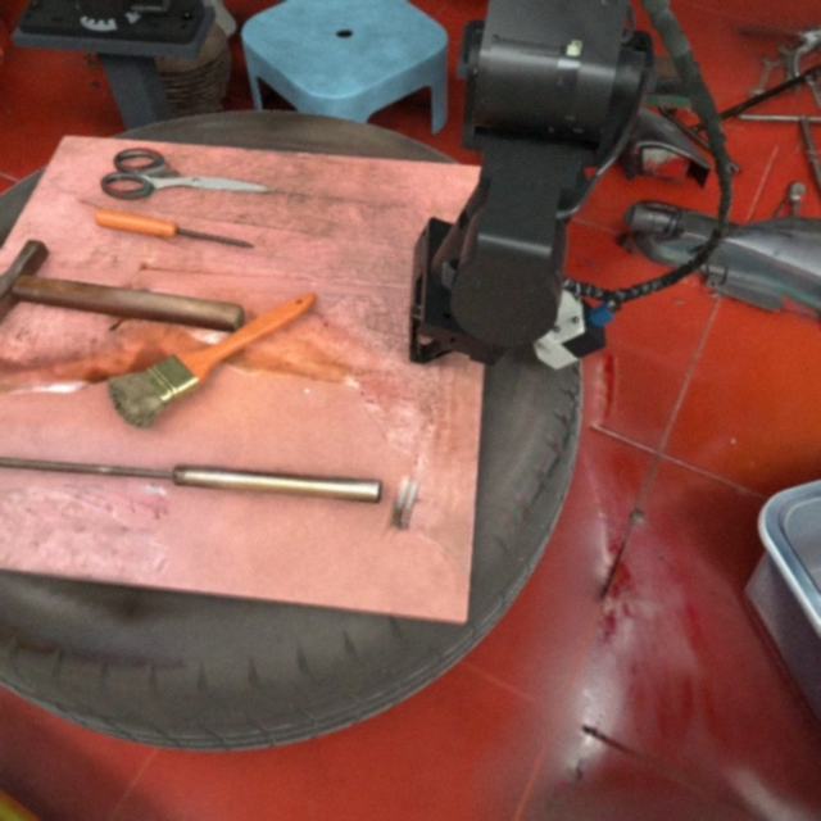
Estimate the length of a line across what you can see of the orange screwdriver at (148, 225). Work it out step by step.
Actual span ≈ 14.2 cm
Endpoints: (93, 216), (248, 242)
Span in pixels = √((248 - 93)² + (242 - 216)²) = 157 px
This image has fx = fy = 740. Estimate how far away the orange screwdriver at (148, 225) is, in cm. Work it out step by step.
Depth = focal length × actual span / span in pixels = 740 × 14.2 / 157 = 66.9 cm
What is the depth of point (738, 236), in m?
0.877
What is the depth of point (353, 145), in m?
0.748
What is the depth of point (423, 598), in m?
0.485
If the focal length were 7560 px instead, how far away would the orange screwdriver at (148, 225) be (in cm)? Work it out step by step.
Depth = focal length × actual span / span in pixels = 7560 × 14.2 / 157 = 683.8 cm
